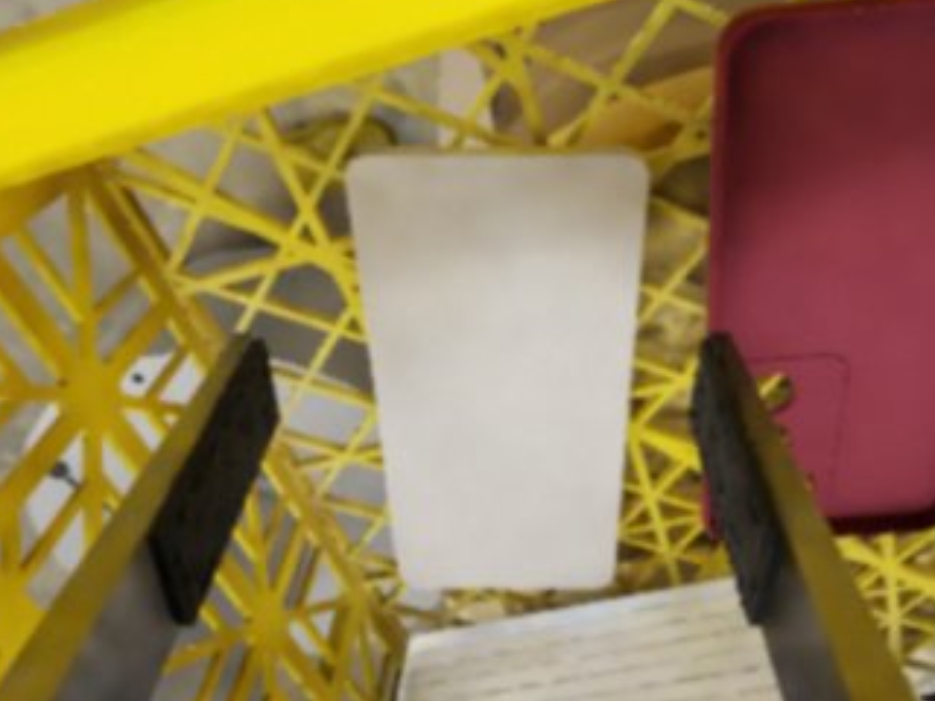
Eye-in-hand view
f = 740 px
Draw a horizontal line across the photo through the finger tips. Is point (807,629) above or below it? Below.
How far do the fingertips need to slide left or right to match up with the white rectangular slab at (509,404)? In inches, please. Right 0.2 inches.
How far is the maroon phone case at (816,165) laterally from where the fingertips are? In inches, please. Right 3.1 inches.
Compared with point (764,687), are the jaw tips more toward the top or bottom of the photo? Top.
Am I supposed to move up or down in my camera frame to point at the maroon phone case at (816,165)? Up.
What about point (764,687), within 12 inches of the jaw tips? Yes.
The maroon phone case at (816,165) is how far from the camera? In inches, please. 7.1 inches.
